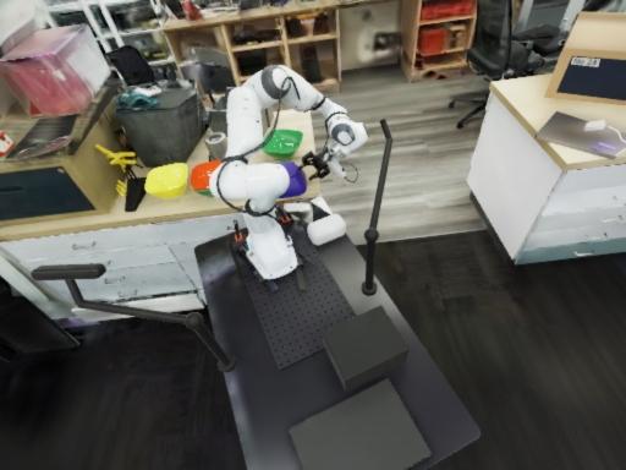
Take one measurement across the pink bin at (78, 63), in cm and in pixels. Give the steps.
Physical size ≈ 49.3 cm
Opposite edges: (19, 101), (97, 44)
Apparent size = √((97 − 19)² + (101 − 44)²) = 97 px
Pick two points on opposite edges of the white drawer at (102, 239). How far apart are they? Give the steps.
Physical size ≈ 75.8 cm
Opposite edges: (11, 251), (159, 232)
Apparent size = √((159 − 11)² + (251 − 232)²) = 149 px
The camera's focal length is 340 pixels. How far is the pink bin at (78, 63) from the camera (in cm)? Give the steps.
Depth = focal length × physical size / apparent size = 340 × 49.3 / 97 = 172.8 cm
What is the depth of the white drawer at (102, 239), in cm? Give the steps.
Depth = focal length × physical size / apparent size = 340 × 75.8 / 149 = 173.0 cm
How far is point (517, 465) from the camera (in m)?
1.532
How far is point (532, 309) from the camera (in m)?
2.006
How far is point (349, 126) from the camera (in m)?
1.372
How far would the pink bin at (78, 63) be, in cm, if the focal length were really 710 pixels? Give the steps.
Depth = focal length × physical size / apparent size = 710 × 49.3 / 97 = 360.9 cm
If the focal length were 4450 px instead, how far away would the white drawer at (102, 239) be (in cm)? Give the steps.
Depth = focal length × physical size / apparent size = 4450 × 75.8 / 149 = 2263.8 cm
